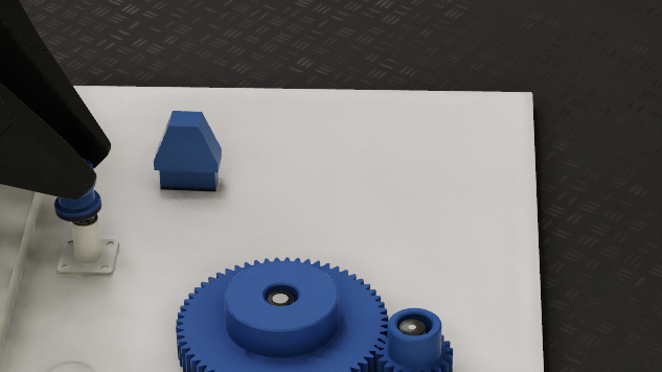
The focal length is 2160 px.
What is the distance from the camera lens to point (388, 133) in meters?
0.732

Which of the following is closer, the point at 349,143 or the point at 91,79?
the point at 349,143

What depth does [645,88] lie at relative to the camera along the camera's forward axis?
764mm

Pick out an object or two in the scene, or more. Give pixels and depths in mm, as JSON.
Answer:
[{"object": "blue block", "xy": [190, 150], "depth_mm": 695}]

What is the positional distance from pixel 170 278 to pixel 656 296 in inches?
5.87

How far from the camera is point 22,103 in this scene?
0.635 metres

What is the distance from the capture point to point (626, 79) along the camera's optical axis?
768mm

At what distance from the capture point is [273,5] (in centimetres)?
81.4

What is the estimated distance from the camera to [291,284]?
632 mm

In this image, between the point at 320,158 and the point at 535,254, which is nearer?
the point at 535,254

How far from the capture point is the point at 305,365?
61.8 cm

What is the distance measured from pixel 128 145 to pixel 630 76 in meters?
0.181

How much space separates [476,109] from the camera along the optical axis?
29.26 inches

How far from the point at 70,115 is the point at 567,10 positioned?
23.0cm

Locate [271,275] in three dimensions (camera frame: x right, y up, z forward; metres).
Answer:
(-0.018, -0.026, 0.636)

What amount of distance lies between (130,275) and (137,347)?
0.117 feet

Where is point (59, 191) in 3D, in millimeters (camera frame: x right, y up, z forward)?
(-82, -2, 649)

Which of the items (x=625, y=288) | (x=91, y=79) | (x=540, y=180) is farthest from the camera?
(x=91, y=79)
